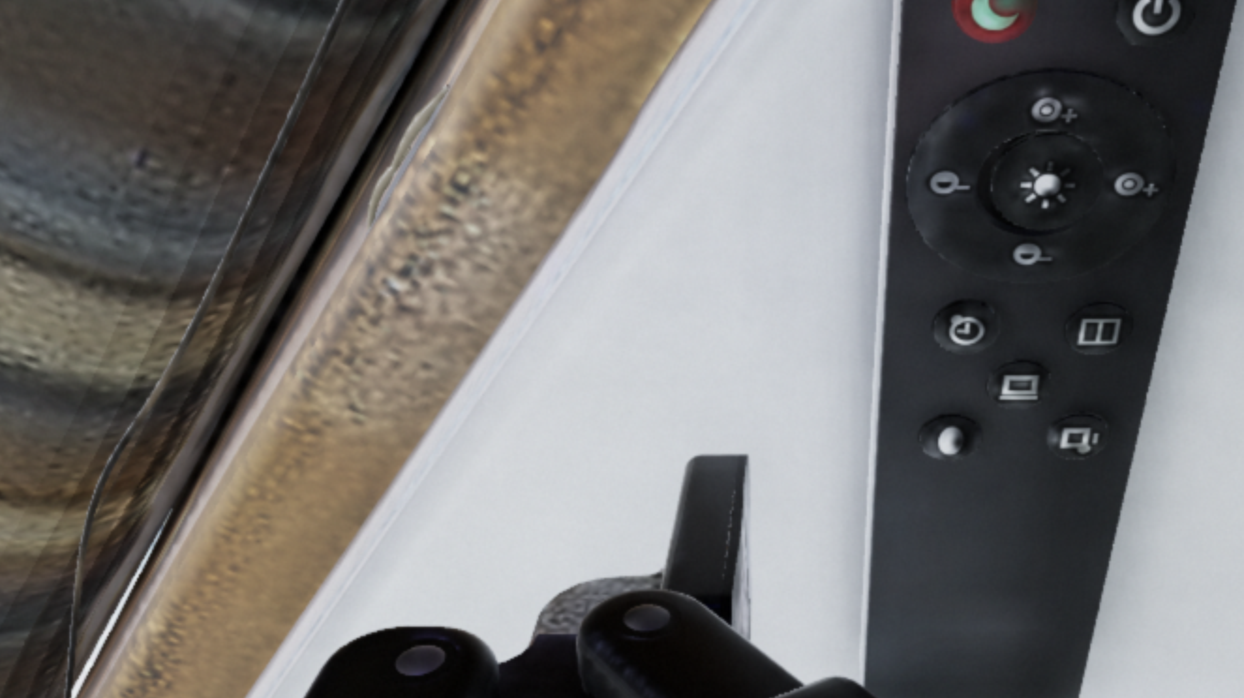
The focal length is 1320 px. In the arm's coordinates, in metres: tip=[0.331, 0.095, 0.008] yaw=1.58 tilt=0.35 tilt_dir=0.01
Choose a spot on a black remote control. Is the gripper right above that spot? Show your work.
Black remote control: pixel (1014, 244)
Going straight down, the gripper lands at: (1033, 388)
Offset right in the image ≈ -0.005 m
Offset up in the image ≈ 0.024 m
Image right, in the arm's axes = (cos(yaw), sin(yaw)) = (cos(1.58), sin(1.58)) = (-0.009, 1.000)
Image up, in the arm's axes = (-sin(yaw), cos(yaw)) = (-1.000, -0.009)
Move = offset right * image right + offset up * image up = -0.005 * (-0.009, 1.000) + 0.024 * (-1.000, -0.009) = (-0.024, -0.005) m
New position = tip + move = (0.331, 0.095) + (-0.024, -0.005) = (0.307, 0.090) m
Distance to move = sqrt((-0.024)^2 + (-0.005)^2) = 0.025 m
Lined up (within 0.02 m)? 0.025 >= 0.02, so no
